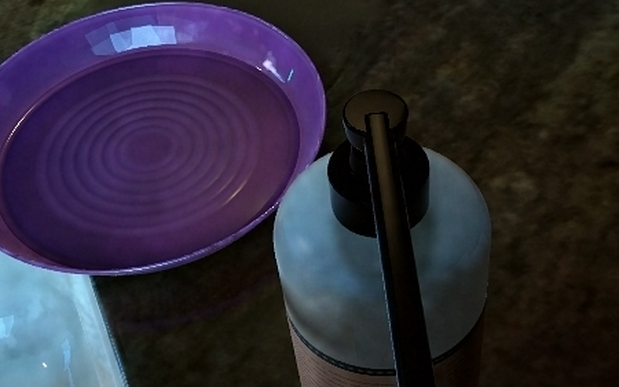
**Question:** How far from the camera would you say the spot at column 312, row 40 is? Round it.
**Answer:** 52 centimetres.

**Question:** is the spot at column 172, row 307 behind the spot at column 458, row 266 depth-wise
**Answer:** Yep.

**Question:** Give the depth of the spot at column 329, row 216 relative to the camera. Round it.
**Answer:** 27 centimetres.

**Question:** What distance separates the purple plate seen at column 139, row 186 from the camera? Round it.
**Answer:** 45 centimetres.

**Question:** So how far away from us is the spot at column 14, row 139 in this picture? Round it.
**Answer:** 49 centimetres.

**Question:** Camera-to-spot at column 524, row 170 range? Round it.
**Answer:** 44 centimetres.

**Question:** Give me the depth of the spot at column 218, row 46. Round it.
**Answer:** 52 centimetres.

